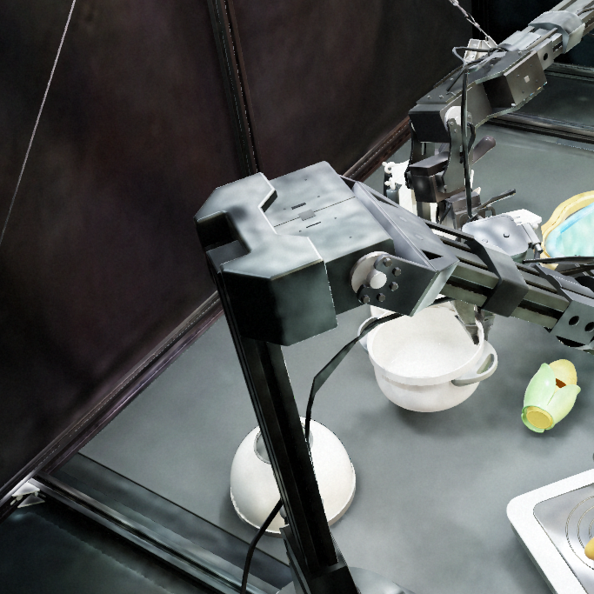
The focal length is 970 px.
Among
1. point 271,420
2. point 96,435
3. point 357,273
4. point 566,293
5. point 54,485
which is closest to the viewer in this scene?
point 357,273

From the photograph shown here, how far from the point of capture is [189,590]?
35.37 inches

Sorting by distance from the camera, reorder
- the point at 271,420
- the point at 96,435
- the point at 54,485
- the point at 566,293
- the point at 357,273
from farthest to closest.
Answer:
the point at 96,435
the point at 54,485
the point at 566,293
the point at 271,420
the point at 357,273

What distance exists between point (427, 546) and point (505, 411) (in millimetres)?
188

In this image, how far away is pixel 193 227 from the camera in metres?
1.155

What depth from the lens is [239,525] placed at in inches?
37.28

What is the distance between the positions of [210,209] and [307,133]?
803mm

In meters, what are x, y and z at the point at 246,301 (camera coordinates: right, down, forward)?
(-0.025, 0.002, 0.476)

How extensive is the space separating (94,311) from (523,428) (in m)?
0.470

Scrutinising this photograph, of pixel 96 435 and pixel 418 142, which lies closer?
pixel 418 142

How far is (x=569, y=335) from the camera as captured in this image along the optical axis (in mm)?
596

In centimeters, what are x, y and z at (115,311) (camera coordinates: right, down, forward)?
(-20.4, 1.7, 108.2)

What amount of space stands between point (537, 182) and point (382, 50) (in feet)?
0.950

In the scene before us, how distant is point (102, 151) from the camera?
99.9 cm

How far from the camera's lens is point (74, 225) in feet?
3.265

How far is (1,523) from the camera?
3.259 feet

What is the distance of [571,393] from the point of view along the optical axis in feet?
3.198

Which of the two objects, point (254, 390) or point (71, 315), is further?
point (71, 315)

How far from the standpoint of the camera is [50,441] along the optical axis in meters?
1.060

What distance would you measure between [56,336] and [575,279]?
58.4cm

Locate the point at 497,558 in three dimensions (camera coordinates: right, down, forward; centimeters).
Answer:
(17.9, 23.5, 87.9)

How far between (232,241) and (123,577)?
519 mm

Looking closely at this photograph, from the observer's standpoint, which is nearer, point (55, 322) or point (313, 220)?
point (313, 220)
